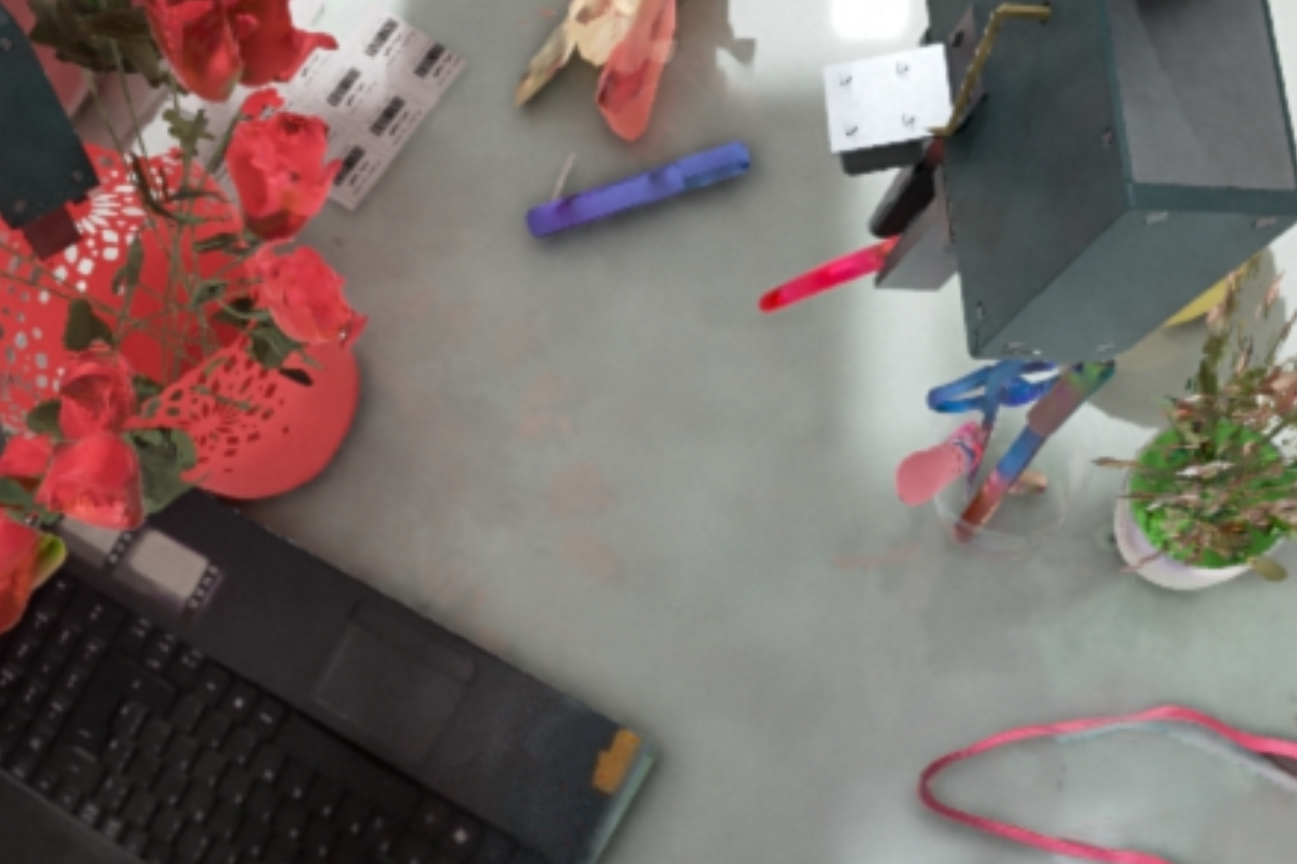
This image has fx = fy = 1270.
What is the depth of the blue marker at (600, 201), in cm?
72.2
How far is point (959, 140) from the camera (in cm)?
35.2
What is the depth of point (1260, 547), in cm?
57.3
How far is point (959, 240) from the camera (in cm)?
35.3
